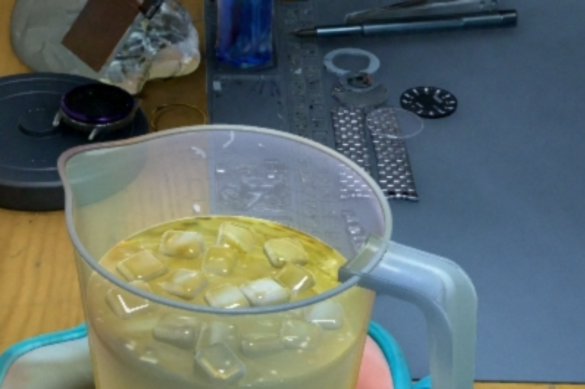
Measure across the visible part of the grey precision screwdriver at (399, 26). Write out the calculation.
Actual span: about 14.0 cm
Edge pixels: (285, 34), (517, 18)
Apparent span = sqrt((517 - 285)^2 + (34 - 18)^2) = 233 px
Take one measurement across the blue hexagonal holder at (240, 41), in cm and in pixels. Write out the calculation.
Actual span: about 3.1 cm
Edge pixels: (217, 32), (271, 35)
Apparent span = sqrt((271 - 217)^2 + (35 - 32)^2) = 54 px
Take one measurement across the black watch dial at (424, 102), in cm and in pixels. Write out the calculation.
Actual span: about 3.2 cm
Edge pixels: (400, 102), (456, 102)
Apparent span = 456 - 400 = 56 px
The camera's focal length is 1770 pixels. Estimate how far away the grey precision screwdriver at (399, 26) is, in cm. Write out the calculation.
Depth = focal length * actual span / apparent span = 1770 * 14.0 / 233 = 106.4 cm
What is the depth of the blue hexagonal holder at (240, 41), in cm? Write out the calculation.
Depth = focal length * actual span / apparent span = 1770 * 3.1 / 54 = 101.6 cm
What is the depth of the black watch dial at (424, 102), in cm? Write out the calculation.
Depth = focal length * actual span / apparent span = 1770 * 3.2 / 56 = 101.1 cm
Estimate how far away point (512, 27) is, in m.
1.058
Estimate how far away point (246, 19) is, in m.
0.995
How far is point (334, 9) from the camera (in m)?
1.075
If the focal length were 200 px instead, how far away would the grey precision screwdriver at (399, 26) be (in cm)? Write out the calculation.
Depth = focal length * actual span / apparent span = 200 * 14.0 / 233 = 12.0 cm
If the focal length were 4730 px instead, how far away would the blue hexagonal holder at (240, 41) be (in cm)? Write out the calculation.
Depth = focal length * actual span / apparent span = 4730 * 3.1 / 54 = 271.5 cm
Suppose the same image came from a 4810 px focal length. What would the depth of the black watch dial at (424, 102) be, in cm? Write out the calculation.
Depth = focal length * actual span / apparent span = 4810 * 3.2 / 56 = 274.9 cm
